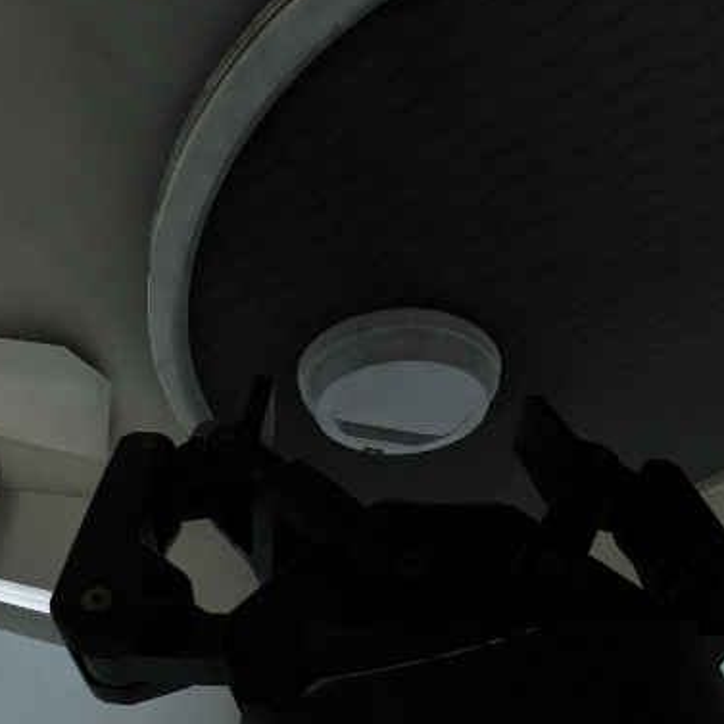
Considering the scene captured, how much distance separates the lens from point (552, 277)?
0.561 ft

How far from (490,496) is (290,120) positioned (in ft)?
0.951

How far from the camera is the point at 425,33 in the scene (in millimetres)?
105

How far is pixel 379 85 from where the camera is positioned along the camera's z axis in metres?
0.116

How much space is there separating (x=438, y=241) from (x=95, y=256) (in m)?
0.144

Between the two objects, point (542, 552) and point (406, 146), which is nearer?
point (542, 552)

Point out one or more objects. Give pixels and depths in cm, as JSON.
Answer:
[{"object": "flat white paper", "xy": [41, 398], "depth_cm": 26.8}]

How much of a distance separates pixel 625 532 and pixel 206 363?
17.7 cm

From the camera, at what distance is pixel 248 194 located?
0.467 ft

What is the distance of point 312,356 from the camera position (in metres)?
0.197

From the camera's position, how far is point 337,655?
0.060 m

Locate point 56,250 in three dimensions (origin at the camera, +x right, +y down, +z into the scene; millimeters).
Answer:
(-133, -52, 180)

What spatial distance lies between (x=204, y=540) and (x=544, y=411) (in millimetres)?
351

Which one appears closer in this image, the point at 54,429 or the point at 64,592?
the point at 64,592

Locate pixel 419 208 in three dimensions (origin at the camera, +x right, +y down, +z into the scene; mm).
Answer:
(19, -49, 149)

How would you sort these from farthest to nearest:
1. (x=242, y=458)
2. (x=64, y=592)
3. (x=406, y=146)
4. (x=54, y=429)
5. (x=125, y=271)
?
(x=54, y=429), (x=125, y=271), (x=406, y=146), (x=242, y=458), (x=64, y=592)

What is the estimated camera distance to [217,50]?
12.4 centimetres

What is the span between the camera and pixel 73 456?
337mm
